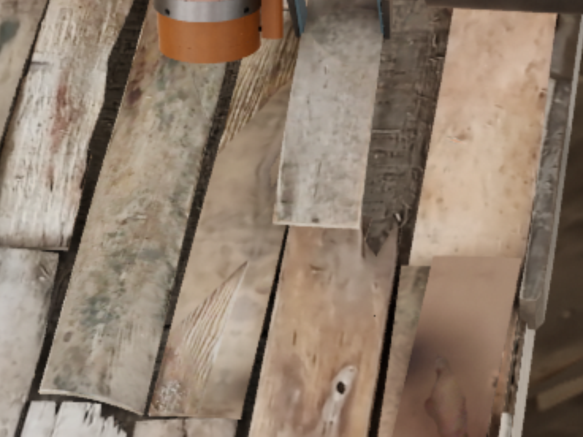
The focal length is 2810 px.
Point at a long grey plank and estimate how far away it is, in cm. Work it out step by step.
Pixel: (328, 106)
Endpoints: (290, 99), (373, 109)
Size in the image = √((373 - 290)² + (109 - 99)²) = 84 px
True size ≈ 6.5 cm
Depth = focal length × true size / size in the image = 2810 × 6.5 / 84 = 217.4 cm
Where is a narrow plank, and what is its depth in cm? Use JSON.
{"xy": [401, 352], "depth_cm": 196.8}
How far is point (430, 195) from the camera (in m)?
2.08
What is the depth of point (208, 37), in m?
1.67
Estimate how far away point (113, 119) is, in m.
2.20
